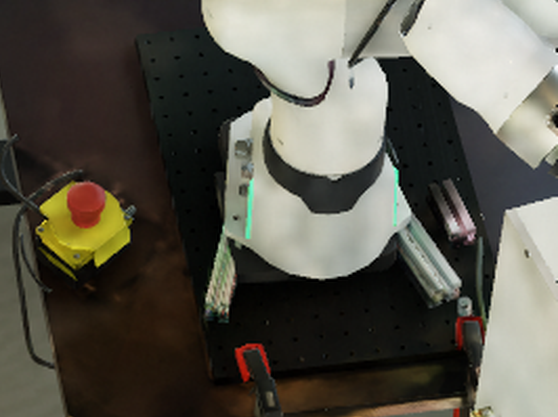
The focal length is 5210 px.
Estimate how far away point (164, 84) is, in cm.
534.8
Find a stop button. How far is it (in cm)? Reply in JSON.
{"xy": [95, 212], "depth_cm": 515.2}
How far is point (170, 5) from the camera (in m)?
5.43
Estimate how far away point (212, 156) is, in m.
5.29
